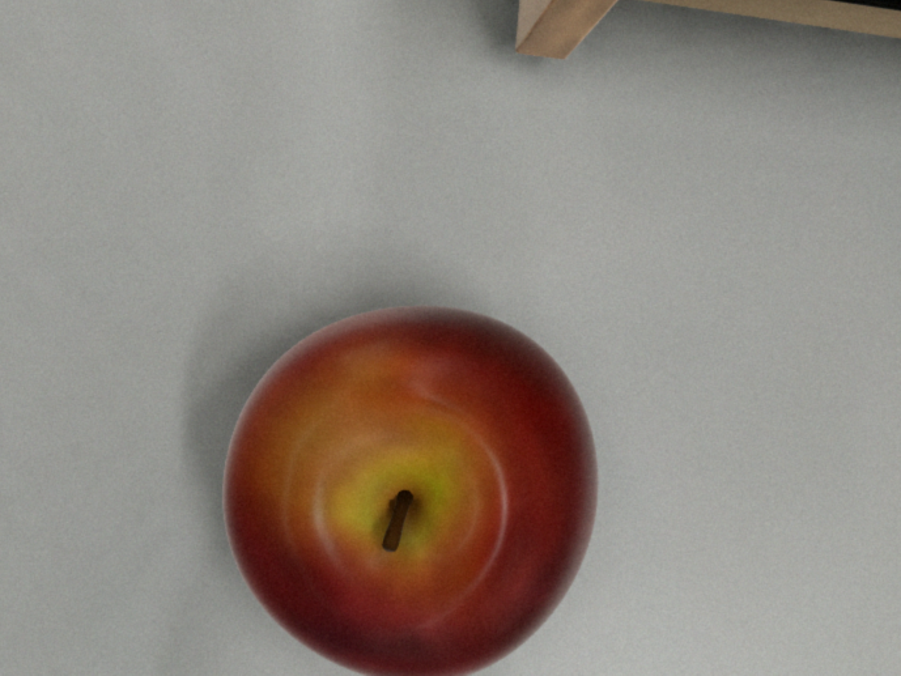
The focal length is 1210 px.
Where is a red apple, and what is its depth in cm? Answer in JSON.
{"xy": [394, 522], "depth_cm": 24.0}
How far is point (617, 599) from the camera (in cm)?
31.4
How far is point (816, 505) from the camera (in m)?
0.33
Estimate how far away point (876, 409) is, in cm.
33.5
